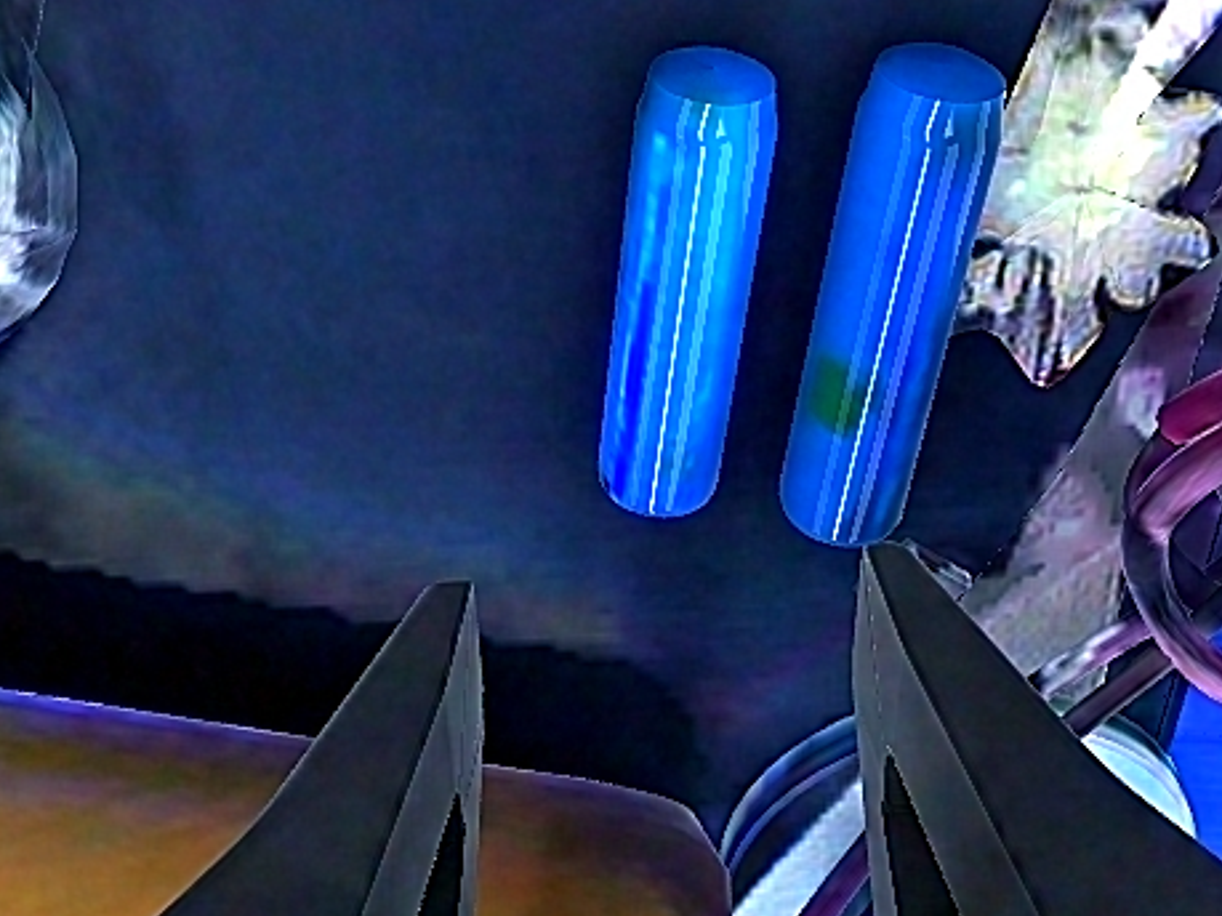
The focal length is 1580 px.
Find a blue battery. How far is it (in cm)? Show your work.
Pixel: (922, 217)
Opposite edges: (822, 278), (955, 311)
Span in the image = √((955 − 822)² + (311 − 278)²) = 137 px
Real span ≈ 1.4 cm
Depth = focal length × real span / span in the image = 1580 × 1.4 / 137 = 16.1 cm
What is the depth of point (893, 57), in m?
0.151
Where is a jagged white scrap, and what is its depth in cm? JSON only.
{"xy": [1074, 99], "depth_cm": 15.8}
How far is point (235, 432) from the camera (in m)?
0.184
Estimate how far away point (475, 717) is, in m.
0.115
